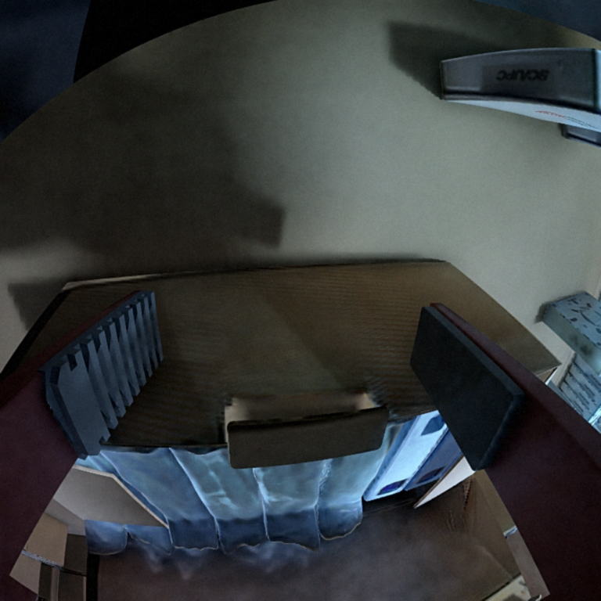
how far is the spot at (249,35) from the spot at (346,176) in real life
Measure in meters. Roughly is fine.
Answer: 0.08m
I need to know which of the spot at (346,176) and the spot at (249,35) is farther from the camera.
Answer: The spot at (346,176)
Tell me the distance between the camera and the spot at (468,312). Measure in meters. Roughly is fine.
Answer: 0.12m
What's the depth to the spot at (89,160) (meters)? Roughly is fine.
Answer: 0.10m
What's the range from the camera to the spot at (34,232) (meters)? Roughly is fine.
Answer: 0.11m
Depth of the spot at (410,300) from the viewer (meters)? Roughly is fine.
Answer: 0.12m
